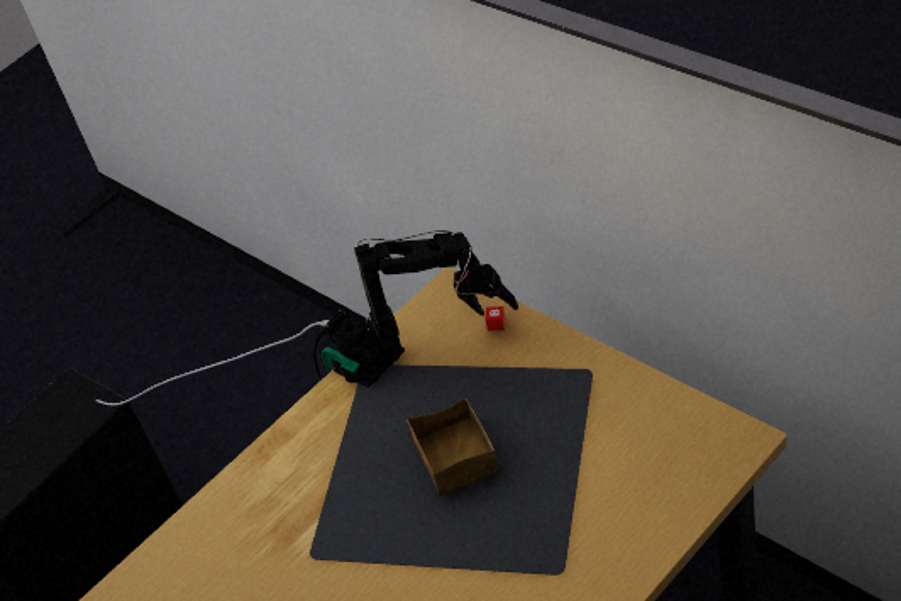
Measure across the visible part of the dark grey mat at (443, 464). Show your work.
Physical size ≈ 39.3 cm
Endpoints: (337, 457), (579, 473)
Apparent size = √((579 − 337)² + (473 − 457)²) = 243 px
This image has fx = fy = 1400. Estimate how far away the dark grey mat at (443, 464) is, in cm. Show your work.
Distance = focal length × physical size ÷ apparent size = 1400 × 39.3 ÷ 243 = 226.4 cm
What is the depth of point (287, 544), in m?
2.170
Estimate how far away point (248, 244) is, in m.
3.678
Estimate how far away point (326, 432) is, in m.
2.314
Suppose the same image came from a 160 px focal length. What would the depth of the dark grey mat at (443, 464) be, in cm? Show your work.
Distance = focal length × physical size ÷ apparent size = 160 × 39.3 ÷ 243 = 25.9 cm
